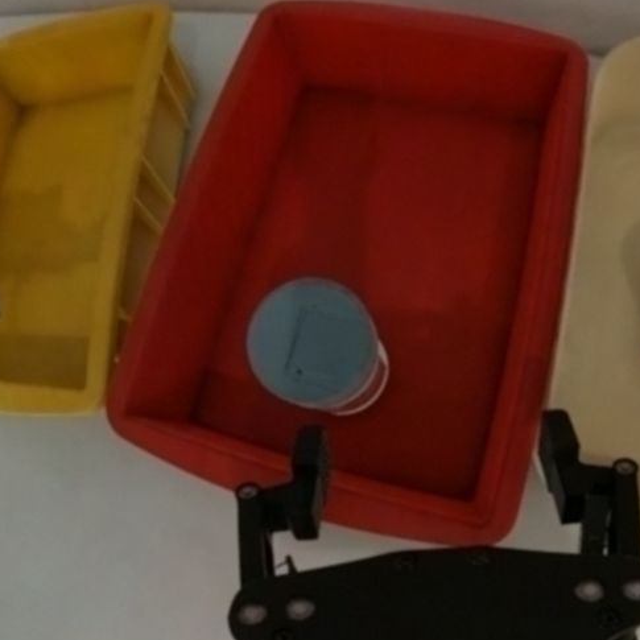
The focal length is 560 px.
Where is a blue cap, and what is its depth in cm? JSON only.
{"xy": [316, 337], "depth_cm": 21.2}
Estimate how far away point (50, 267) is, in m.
0.33
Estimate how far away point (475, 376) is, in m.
0.28
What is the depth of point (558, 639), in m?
0.09
